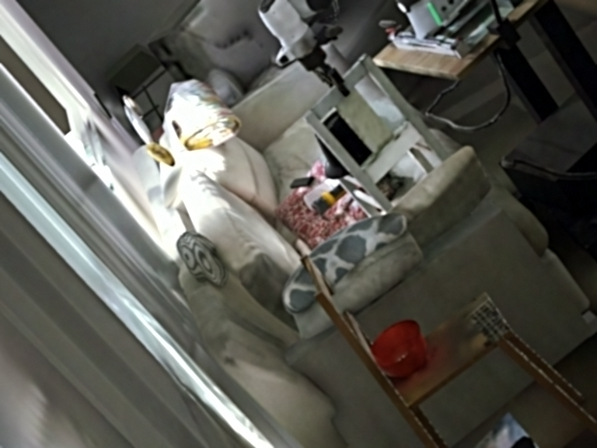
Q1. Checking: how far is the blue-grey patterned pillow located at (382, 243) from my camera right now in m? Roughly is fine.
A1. 3.4m

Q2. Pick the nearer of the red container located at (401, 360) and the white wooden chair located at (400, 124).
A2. The red container

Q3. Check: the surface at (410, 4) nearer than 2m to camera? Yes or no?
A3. No

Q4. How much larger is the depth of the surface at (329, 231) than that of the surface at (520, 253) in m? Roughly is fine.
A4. 0.6m

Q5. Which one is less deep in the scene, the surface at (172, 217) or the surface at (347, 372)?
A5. The surface at (347, 372)

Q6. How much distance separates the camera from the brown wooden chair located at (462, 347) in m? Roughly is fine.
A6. 3.3m

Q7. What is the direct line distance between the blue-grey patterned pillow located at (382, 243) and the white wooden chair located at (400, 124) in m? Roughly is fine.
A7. 0.5m

